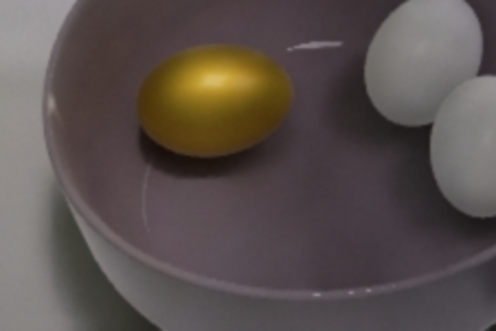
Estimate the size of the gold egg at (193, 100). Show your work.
True span ≈ 6.0 cm
Endpoints: (136, 100), (291, 100)
Span in the image = 291 − 136 = 155 px
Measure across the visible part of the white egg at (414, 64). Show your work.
True span ≈ 5.6 cm
Endpoints: (375, 106), (470, 6)
Span in the image = √((470 − 375)² + (106 − 6)²) = 138 px
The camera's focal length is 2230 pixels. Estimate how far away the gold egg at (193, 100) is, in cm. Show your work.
Depth = focal length × true span ÷ span in the image = 2230 × 6.0 ÷ 155 = 86.3 cm
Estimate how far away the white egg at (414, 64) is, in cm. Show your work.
Depth = focal length × true span ÷ span in the image = 2230 × 5.6 ÷ 138 = 90.5 cm
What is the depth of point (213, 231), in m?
0.858
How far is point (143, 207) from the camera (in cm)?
86.4
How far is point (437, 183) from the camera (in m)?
0.858
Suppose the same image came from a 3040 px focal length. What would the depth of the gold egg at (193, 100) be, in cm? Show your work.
Depth = focal length × true span ÷ span in the image = 3040 × 6.0 ÷ 155 = 117.7 cm
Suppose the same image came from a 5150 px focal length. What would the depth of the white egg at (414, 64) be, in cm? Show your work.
Depth = focal length × true span ÷ span in the image = 5150 × 5.6 ÷ 138 = 209.0 cm
